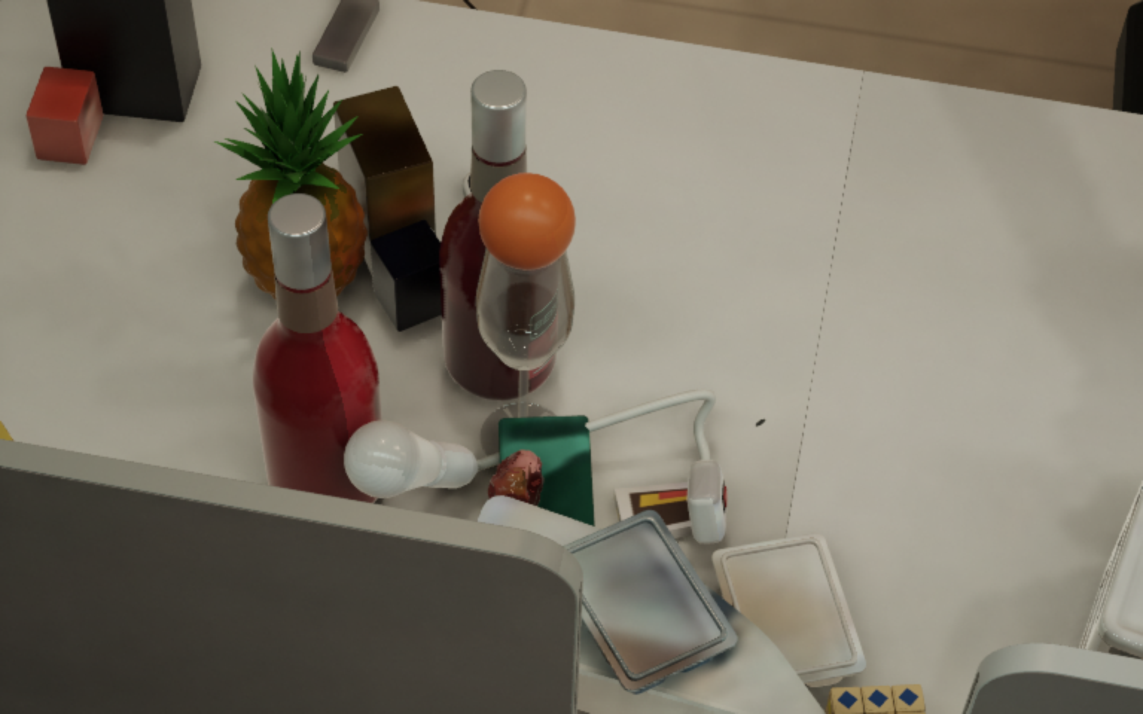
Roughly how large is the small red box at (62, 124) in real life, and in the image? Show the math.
Physical span ≈ 7.1 cm
Opposite edges: (59, 161), (69, 68)
Apparent span = √((69 − 59)² + (161 − 68)²) = 94 px
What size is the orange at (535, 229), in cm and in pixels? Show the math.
Physical span ≈ 5.9 cm
Opposite edges: (492, 186), (561, 255)
Apparent span = √((561 − 492)² + (255 − 186)²) = 98 px
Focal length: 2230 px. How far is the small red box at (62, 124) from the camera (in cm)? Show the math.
Depth = focal length × physical span / apparent span = 2230 × 7.1 / 94 = 168.4 cm
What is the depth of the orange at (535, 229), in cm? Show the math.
Depth = focal length × physical span / apparent span = 2230 × 5.9 / 98 = 134.3 cm
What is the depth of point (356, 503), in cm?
111.8
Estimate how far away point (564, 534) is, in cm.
141.8
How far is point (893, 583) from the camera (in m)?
1.496
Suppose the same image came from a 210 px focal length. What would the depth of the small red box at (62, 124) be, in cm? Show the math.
Depth = focal length × physical span / apparent span = 210 × 7.1 / 94 = 15.9 cm
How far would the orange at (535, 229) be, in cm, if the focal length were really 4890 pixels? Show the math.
Depth = focal length × physical span / apparent span = 4890 × 5.9 / 98 = 294.4 cm
